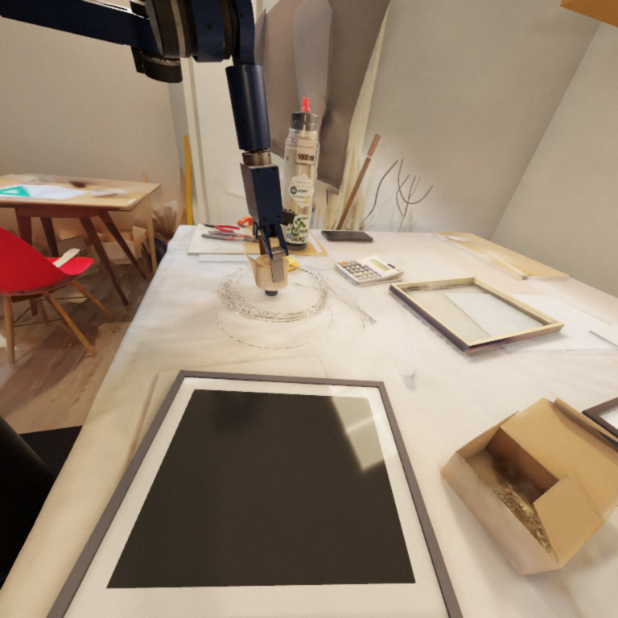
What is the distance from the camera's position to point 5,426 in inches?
17.99

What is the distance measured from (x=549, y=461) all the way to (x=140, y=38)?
0.895 m

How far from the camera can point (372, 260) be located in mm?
693

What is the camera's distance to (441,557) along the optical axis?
19.9cm

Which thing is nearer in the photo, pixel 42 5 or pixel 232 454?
pixel 232 454

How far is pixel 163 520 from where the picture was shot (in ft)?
0.660

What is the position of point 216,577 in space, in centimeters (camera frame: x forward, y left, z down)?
(17.8, 6.5, 18.7)

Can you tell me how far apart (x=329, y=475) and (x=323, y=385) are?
10.6 centimetres

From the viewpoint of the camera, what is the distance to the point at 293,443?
26.3 centimetres

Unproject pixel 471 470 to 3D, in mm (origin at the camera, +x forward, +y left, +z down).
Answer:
(230, -146, 145)

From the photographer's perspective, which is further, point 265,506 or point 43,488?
point 43,488

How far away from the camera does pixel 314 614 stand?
16.9 cm

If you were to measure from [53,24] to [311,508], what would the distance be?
85.7 centimetres

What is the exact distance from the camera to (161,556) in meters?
0.184

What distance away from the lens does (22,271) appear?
115.7 cm

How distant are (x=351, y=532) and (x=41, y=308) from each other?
215.3cm
